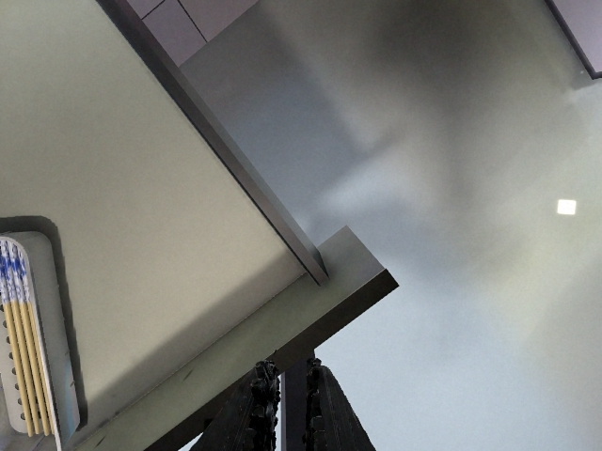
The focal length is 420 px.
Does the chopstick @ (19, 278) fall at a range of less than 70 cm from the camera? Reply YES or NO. YES.
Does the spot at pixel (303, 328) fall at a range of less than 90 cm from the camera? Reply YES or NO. YES.
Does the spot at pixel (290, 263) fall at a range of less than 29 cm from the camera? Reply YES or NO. NO.
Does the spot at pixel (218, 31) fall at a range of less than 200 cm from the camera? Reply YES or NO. YES.
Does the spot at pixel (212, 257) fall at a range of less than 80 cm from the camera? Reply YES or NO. YES.
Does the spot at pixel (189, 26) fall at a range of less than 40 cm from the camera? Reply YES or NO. NO.
